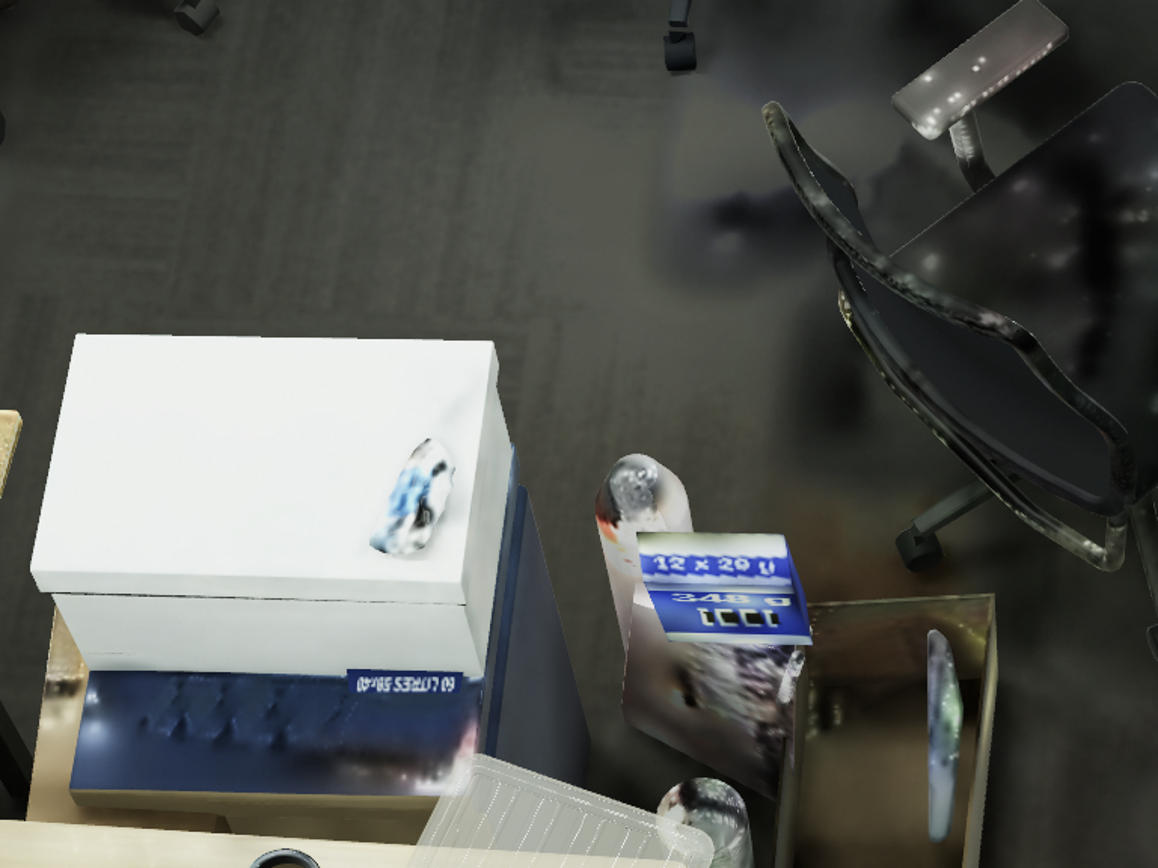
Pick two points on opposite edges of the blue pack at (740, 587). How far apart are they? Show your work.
Actual span ≈ 19.5 cm
Edge pixels: (645, 586), (803, 589)
Span in the image = sqrt((803 - 645)^2 + (589 - 586)^2) = 158 px
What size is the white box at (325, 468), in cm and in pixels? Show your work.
Actual span ≈ 51.2 cm
Edge pixels: (51, 460), (483, 473)
Span in the image = sqrt((483 - 51)^2 + (473 - 460)^2) = 432 px
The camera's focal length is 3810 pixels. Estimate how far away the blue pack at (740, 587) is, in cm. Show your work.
Depth = focal length * actual span / span in the image = 3810 * 19.5 / 158 = 470.2 cm
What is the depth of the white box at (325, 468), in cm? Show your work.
Depth = focal length * actual span / span in the image = 3810 * 51.2 / 432 = 451.6 cm
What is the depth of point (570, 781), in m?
5.124
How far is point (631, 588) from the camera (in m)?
4.967
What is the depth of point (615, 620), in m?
5.389
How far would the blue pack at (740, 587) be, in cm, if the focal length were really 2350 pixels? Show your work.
Depth = focal length * actual span / span in the image = 2350 * 19.5 / 158 = 290.0 cm
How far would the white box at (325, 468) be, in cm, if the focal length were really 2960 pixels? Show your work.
Depth = focal length * actual span / span in the image = 2960 * 51.2 / 432 = 350.8 cm
